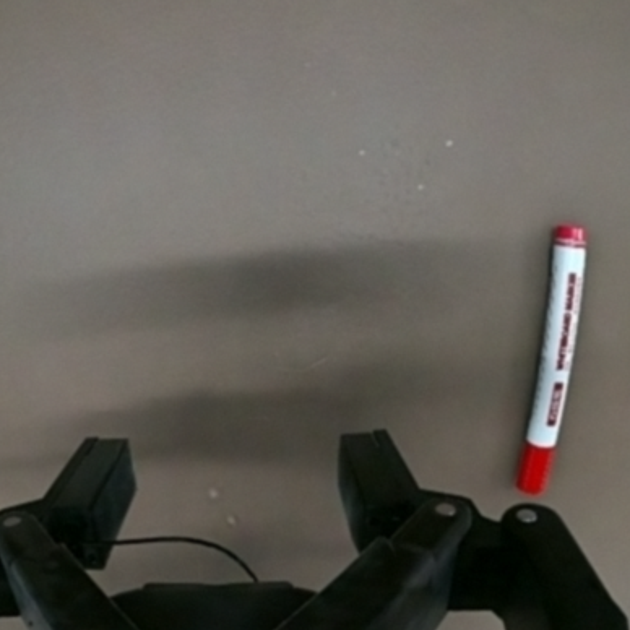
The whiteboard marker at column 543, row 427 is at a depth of 0.255 m.
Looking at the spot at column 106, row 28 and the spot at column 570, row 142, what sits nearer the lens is the spot at column 106, row 28.
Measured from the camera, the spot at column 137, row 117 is 0.220 m away.
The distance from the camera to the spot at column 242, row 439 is 0.254 m.
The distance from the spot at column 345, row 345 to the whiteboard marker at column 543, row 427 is 0.115 m.
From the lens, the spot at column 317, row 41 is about 0.223 m away.
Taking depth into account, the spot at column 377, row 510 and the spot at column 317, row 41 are 0.202 m apart.
